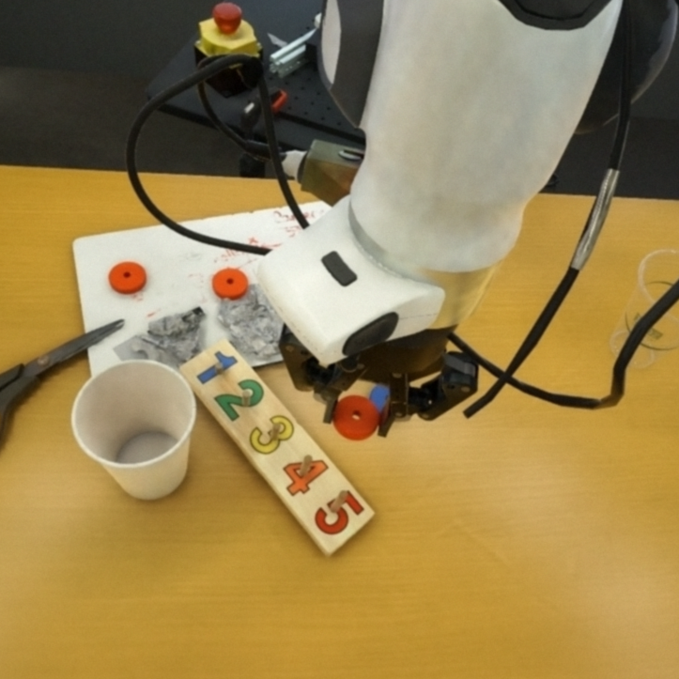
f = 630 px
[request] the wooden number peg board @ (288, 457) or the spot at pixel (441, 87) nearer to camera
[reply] the spot at pixel (441, 87)
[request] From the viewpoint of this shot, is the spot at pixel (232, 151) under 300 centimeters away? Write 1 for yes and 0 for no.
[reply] 1
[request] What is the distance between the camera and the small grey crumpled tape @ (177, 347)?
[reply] about 60.2 centimeters
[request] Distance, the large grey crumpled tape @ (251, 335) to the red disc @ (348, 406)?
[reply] about 16.2 centimeters
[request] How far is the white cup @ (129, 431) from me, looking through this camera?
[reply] about 55.2 centimeters
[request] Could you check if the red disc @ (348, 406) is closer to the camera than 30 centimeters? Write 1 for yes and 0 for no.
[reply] 0
